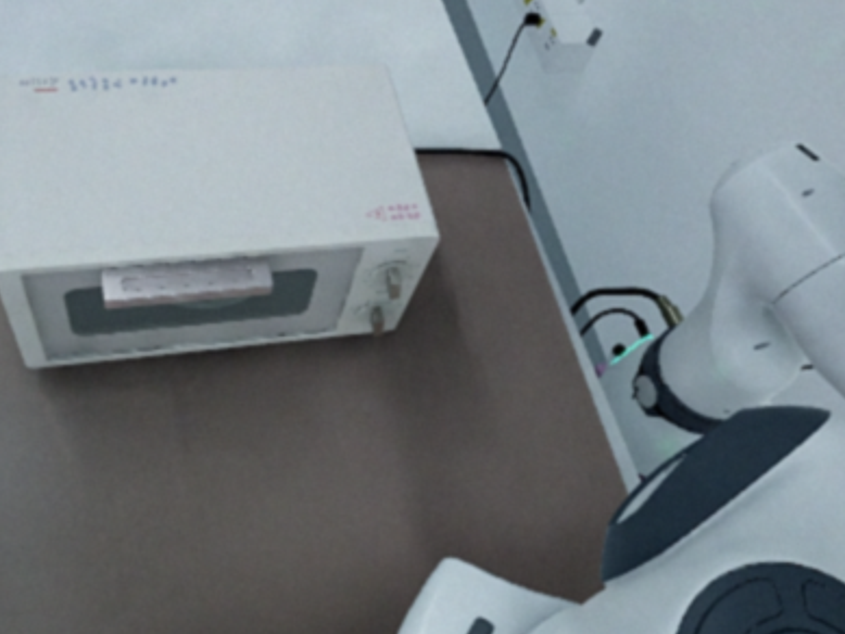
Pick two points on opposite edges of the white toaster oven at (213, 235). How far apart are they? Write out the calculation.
True size ≈ 26.0 cm
Edge pixels: (199, 69), (224, 347)
Apparent size = √((224 − 199)² + (347 − 69)²) = 279 px
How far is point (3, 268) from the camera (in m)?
0.63
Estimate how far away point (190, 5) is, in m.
1.08
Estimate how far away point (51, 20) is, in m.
1.03
